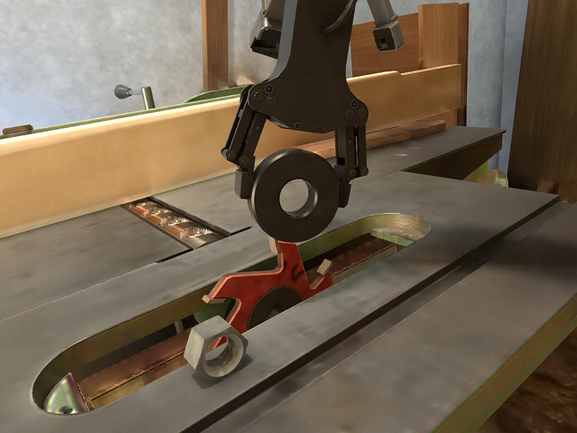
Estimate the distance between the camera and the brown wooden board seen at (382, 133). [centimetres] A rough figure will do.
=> approximately 88 cm
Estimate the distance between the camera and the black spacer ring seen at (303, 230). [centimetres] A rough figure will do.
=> approximately 31 cm
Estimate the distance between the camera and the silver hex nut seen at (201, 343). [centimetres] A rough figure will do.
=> approximately 26 cm
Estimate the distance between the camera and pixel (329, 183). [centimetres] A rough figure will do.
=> approximately 31 cm
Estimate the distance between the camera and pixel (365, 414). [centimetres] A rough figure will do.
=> approximately 23 cm
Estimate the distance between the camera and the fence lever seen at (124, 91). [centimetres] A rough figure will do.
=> approximately 95 cm
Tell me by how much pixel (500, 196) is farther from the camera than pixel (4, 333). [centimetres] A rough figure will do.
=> approximately 16 cm
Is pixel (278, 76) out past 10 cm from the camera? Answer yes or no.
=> yes
